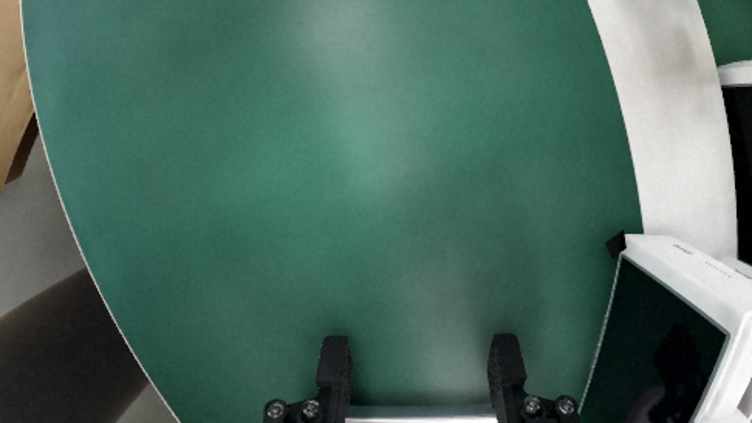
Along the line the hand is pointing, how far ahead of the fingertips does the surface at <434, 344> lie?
Roughly 0.2 inches
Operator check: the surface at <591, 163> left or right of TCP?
Right
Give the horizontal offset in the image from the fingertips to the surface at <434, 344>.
Right by 0.2 inches
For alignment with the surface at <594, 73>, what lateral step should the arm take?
Right by 2.0 inches
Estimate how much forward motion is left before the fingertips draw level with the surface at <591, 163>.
Roughly 1.0 inches
